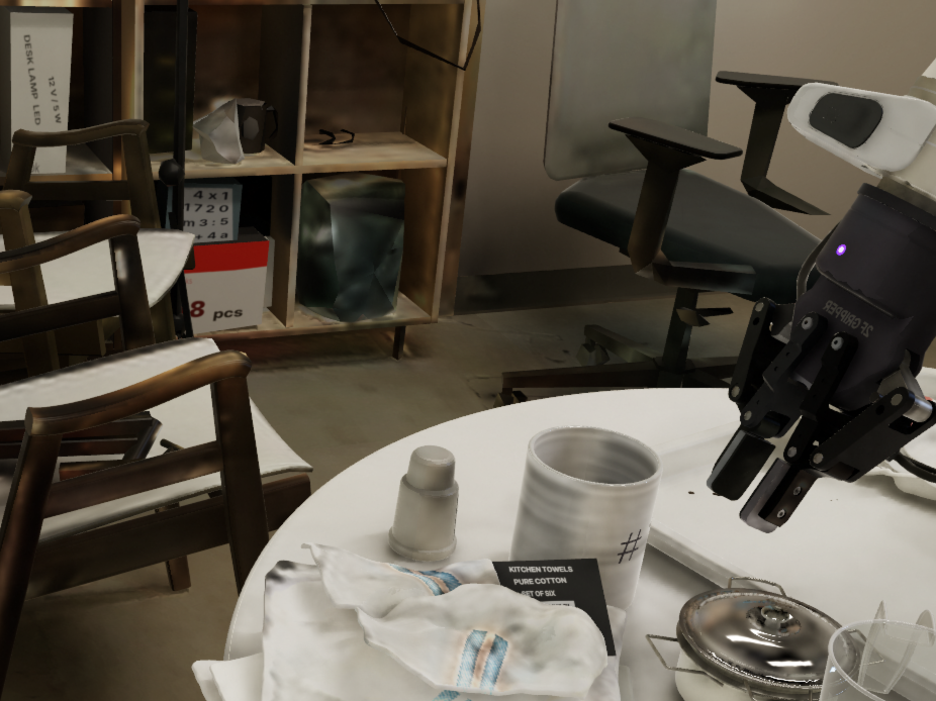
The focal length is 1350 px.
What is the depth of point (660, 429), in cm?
109.2
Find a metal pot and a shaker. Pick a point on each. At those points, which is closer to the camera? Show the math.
Metal pot: pixel (715, 665), depth: about 73.8 cm
Shaker: pixel (411, 539), depth: about 87.8 cm
Compare the depths: 73.8 < 87.8
Answer: metal pot
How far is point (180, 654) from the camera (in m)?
2.047
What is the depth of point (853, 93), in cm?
64.8
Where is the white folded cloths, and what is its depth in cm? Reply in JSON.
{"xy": [443, 635], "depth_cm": 69.7}
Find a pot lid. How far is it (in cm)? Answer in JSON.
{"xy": [750, 631], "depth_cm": 74.0}
